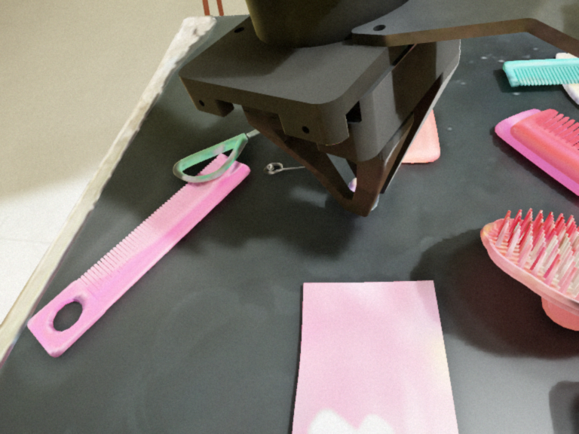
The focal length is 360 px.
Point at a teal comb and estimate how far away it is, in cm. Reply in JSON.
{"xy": [563, 69], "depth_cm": 24.4}
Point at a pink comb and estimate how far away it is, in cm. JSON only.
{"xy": [201, 204], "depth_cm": 21.6}
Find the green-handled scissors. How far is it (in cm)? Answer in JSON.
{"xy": [178, 167], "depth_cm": 23.0}
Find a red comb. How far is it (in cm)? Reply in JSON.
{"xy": [530, 130], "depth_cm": 20.7}
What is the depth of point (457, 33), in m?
0.087
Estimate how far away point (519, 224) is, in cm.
14.9
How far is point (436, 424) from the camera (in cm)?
13.7
